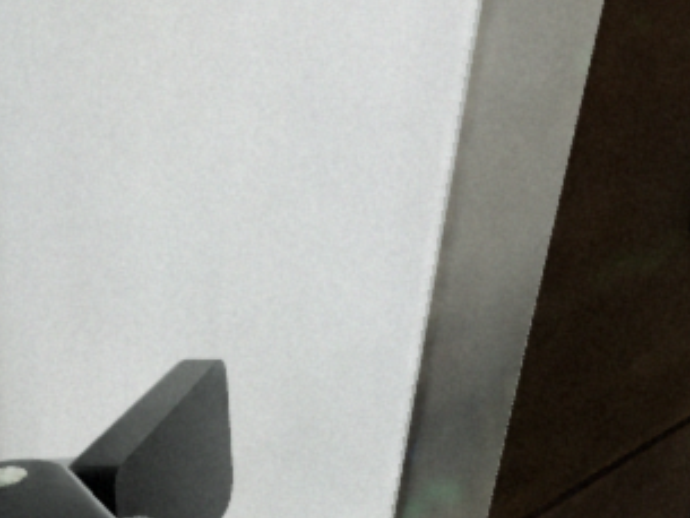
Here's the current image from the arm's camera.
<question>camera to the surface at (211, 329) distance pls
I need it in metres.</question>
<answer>about 0.226 metres</answer>
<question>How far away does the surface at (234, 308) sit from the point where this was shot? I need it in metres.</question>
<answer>about 0.214 metres</answer>
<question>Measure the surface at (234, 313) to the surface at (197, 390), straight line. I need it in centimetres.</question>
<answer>about 10.6 centimetres</answer>
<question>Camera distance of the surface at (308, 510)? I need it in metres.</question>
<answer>about 0.203 metres</answer>
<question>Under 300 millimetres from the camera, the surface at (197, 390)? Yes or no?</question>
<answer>yes</answer>
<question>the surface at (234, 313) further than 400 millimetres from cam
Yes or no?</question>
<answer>no</answer>
